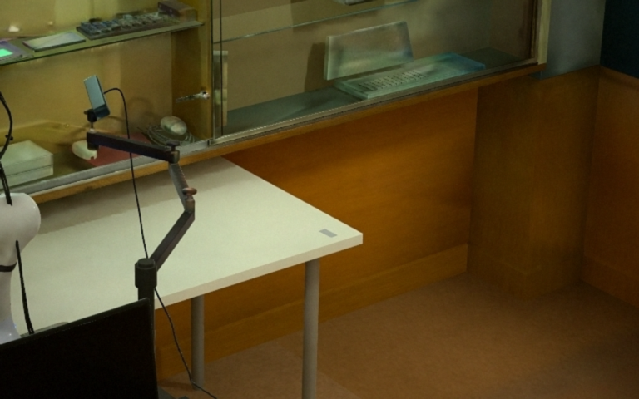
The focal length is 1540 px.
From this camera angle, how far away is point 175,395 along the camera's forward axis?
4832mm

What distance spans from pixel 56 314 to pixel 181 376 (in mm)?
1302

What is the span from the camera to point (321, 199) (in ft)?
16.790

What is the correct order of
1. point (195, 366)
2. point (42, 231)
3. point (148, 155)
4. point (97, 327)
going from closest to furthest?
point (97, 327) → point (148, 155) → point (42, 231) → point (195, 366)

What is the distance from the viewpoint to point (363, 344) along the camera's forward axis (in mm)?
5151

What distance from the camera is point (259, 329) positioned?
16.784 feet

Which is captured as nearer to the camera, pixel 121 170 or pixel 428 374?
pixel 121 170

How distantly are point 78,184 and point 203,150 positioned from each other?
404 mm

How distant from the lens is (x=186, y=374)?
194.93 inches

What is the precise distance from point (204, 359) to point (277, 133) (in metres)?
0.903

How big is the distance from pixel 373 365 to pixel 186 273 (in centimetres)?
128.1

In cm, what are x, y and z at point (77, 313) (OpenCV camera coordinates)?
(-58.1, 27.5, 369.3)

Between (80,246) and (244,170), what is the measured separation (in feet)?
2.228

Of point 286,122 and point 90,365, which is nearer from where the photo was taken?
point 90,365

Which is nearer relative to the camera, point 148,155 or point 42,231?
point 148,155

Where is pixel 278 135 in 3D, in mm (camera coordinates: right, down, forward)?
(-121, -187, 4522)

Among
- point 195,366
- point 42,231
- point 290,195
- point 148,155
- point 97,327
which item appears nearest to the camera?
point 97,327

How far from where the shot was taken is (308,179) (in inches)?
198.79

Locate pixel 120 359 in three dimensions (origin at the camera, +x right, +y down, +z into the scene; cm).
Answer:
(-36.8, 29.6, 284.1)

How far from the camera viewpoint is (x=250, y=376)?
4.948 metres

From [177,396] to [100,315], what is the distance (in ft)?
6.793

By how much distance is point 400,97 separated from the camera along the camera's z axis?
4.783m

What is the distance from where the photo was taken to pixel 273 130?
14.791 ft
